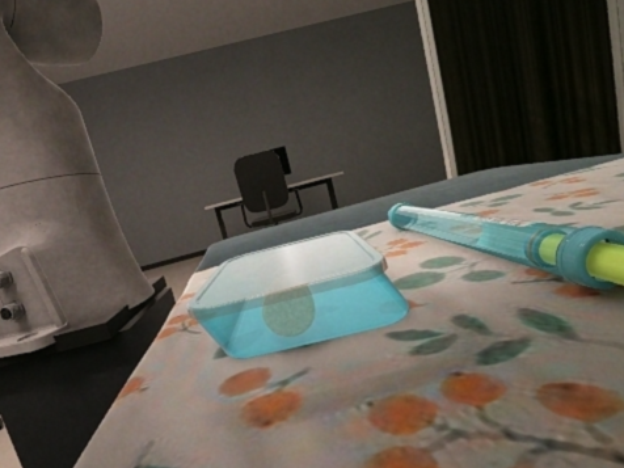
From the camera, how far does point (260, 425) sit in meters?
0.14

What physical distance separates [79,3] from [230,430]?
0.46m

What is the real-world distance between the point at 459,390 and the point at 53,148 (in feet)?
1.22

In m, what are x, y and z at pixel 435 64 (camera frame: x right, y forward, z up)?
(0.306, 0.961, 0.423)

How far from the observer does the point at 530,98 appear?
1029 mm

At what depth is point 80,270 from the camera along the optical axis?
0.32 meters

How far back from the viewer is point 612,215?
0.31 m

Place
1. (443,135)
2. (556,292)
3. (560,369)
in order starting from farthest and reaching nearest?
(443,135) → (556,292) → (560,369)

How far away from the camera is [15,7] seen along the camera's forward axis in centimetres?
32.0

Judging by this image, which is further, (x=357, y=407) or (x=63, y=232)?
(x=63, y=232)

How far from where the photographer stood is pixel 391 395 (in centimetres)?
14.3

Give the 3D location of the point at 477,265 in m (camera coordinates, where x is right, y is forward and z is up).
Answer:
(0.114, 0.267, -0.022)

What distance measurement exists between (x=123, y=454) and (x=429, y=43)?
1058 millimetres

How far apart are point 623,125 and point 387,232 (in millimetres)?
1025

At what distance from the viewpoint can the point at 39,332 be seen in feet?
0.99

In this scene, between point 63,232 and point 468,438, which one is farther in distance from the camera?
point 63,232

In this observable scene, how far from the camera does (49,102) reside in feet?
1.06
